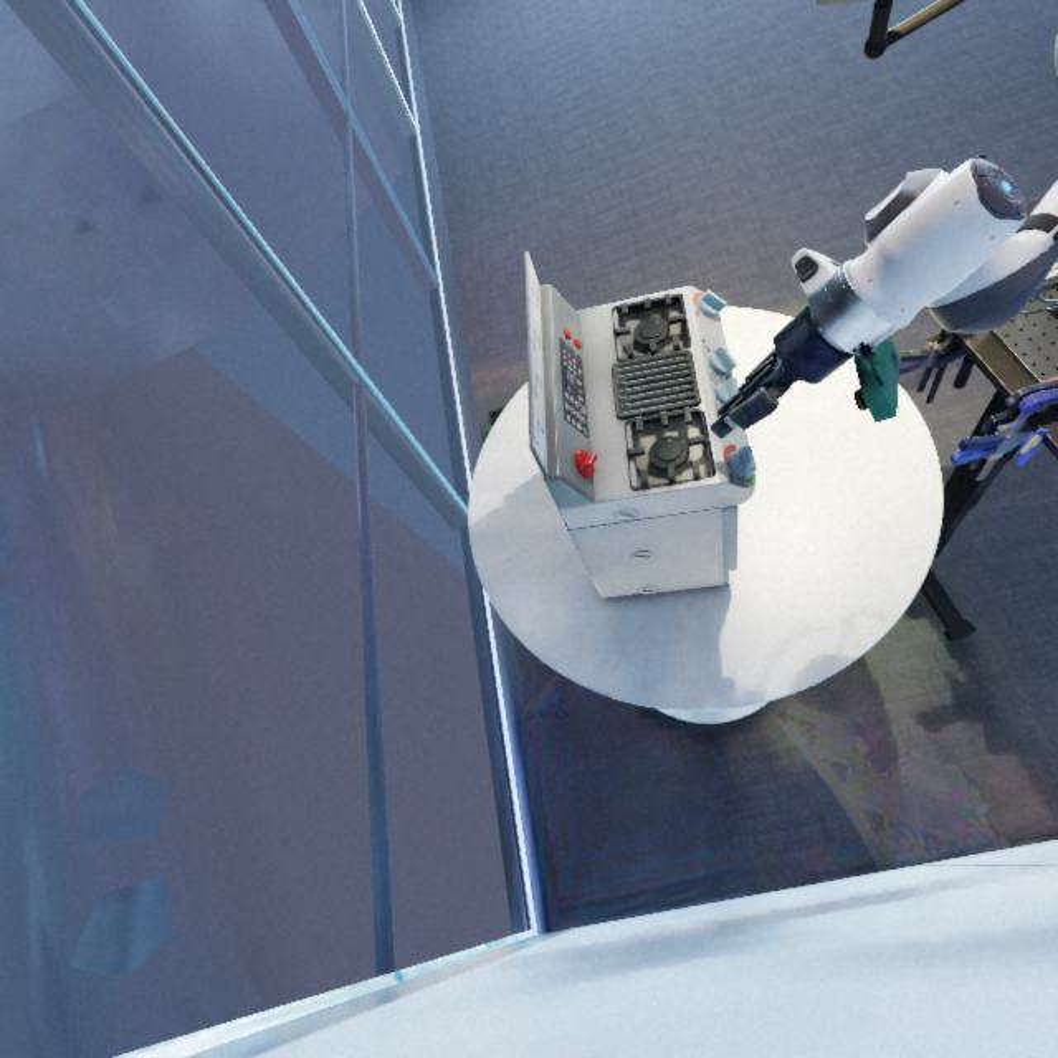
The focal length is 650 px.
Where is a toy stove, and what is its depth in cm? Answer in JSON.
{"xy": [625, 369], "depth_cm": 98.5}
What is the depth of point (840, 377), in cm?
129.9
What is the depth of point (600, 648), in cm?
118.7
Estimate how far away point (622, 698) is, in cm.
113.7
